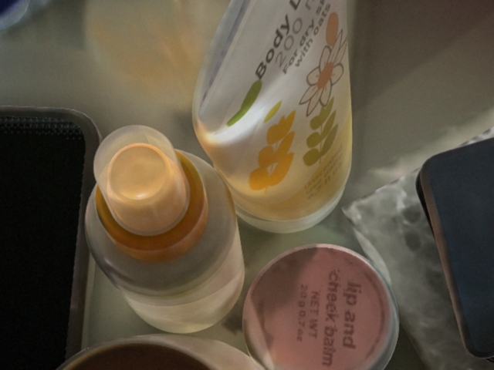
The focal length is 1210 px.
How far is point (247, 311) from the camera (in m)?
0.384
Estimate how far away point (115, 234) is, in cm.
30.6
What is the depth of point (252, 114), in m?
0.293
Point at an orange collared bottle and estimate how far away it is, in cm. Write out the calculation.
Position in the image: (197, 293)
Endpoints: (105, 275), (236, 218)
Size in pixels = √((236 - 105)² + (275 - 218)²) = 143 px
Physical size ≈ 3.9 cm
Depth = focal length × physical size / size in pixels = 1210 × 3.9 / 143 = 33.0 cm
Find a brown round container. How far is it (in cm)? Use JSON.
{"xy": [226, 358], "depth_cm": 35.5}
